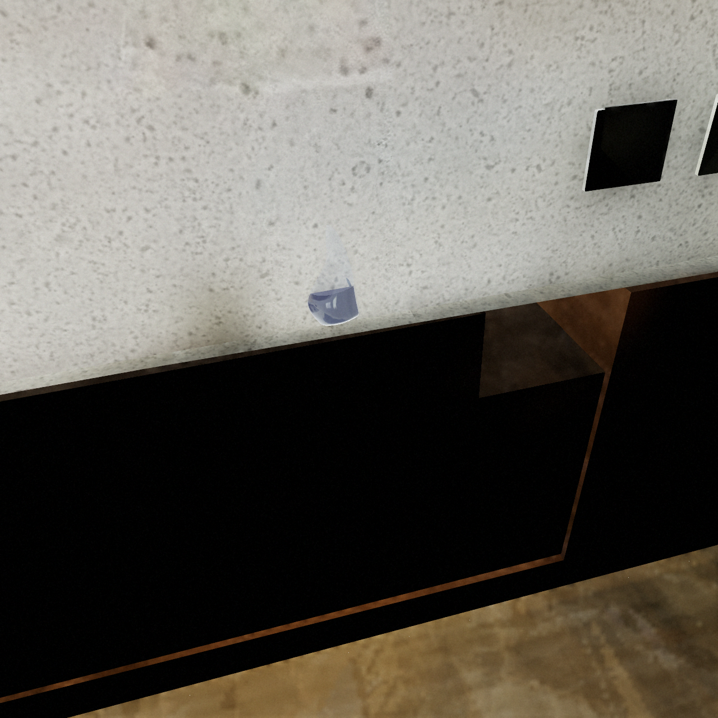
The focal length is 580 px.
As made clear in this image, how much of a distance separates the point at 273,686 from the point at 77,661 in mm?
414

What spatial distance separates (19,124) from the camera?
25.03 inches

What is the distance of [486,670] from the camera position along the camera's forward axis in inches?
50.82

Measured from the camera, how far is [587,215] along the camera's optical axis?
871 mm

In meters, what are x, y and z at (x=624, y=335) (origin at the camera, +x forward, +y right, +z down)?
(1.003, 0.458, -0.040)

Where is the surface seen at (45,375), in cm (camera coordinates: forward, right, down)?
(81.0, -43.6, 2.3)

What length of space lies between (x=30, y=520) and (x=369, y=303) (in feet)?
2.13

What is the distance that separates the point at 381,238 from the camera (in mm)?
814

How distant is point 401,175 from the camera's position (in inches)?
30.28

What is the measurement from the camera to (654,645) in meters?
1.31

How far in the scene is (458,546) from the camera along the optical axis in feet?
4.14

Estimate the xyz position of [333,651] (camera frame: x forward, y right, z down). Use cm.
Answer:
(134.5, -5.9, 67.7)

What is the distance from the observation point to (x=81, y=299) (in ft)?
2.50

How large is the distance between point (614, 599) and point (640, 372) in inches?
26.04

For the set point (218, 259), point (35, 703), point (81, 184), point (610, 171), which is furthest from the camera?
point (35, 703)

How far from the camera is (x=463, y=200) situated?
81.0 centimetres

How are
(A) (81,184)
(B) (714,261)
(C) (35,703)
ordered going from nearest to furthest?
1. (A) (81,184)
2. (B) (714,261)
3. (C) (35,703)

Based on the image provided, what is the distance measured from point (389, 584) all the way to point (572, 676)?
44.4 cm

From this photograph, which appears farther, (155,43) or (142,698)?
(142,698)

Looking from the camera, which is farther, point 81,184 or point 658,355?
point 658,355

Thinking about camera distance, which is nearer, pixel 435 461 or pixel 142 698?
pixel 435 461

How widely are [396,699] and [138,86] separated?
1.24 m

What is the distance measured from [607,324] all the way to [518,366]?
171 mm
